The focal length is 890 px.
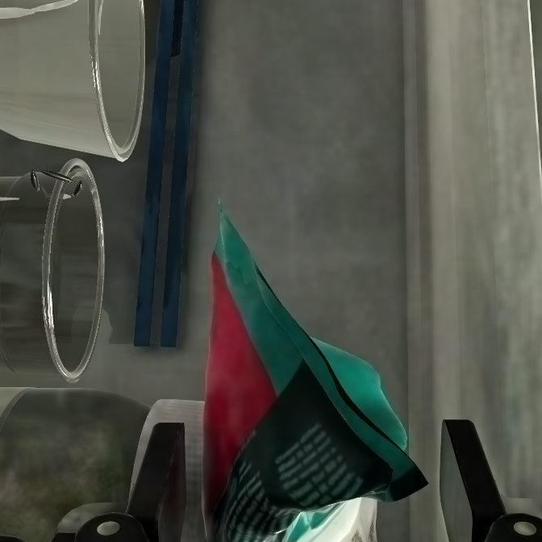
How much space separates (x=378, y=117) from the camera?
1.200 ft

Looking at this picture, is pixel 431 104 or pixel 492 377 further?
pixel 431 104

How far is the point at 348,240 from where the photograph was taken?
0.351 m

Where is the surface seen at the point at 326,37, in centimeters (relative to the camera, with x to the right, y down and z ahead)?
(2.4, -10.0, 37.7)

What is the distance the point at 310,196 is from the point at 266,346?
0.611ft

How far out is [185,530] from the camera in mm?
214

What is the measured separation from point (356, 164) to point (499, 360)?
0.145 meters

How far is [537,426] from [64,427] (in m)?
0.120

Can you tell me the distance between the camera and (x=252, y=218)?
0.355 metres

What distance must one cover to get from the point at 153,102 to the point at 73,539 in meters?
0.233

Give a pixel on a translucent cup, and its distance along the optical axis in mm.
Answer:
(68, 37), 262 mm

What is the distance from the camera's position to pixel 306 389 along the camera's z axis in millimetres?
166

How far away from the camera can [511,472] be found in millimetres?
224

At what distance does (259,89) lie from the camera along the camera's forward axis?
371 millimetres

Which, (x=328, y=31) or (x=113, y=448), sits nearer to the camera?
(x=113, y=448)

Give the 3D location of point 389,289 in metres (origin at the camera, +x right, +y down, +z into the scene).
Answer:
(0.046, 0.007, 0.345)

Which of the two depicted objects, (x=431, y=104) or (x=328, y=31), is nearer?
(x=431, y=104)

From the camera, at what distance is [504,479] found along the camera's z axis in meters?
0.226
